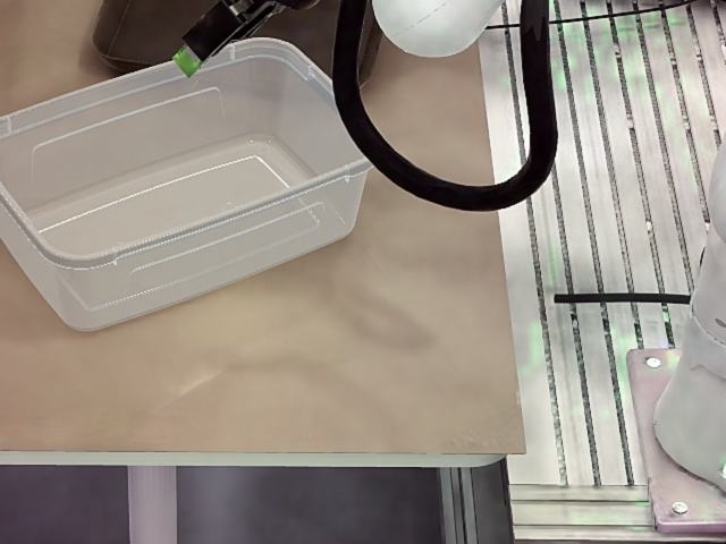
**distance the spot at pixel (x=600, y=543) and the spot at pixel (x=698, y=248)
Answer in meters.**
0.41

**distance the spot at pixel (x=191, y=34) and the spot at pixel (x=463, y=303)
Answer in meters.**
0.34

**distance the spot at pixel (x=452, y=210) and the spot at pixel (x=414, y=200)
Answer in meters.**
0.04

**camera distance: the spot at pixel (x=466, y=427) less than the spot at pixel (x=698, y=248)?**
Yes.

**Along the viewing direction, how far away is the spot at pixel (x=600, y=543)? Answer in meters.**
2.09

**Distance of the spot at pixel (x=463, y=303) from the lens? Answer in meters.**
2.09

